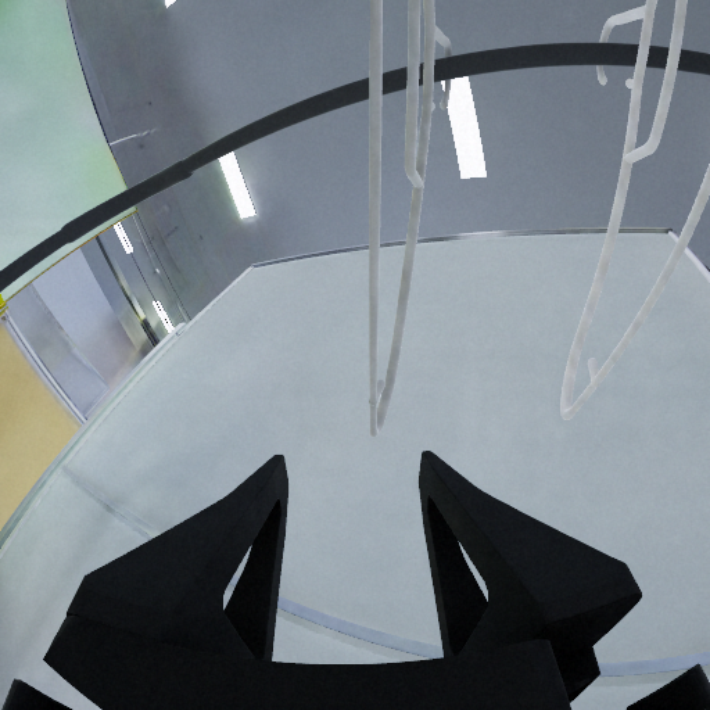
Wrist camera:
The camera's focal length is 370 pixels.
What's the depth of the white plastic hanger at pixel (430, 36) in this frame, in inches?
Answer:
Approximately 5.6 in.
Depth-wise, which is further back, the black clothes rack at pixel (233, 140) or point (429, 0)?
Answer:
It would be the black clothes rack at pixel (233, 140).
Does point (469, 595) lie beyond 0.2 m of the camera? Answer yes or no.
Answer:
No.
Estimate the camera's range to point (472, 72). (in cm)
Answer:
It's about 20.4 cm away.
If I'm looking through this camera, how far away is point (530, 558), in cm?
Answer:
The depth is 4.9 cm.
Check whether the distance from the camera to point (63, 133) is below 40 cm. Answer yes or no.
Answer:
No.
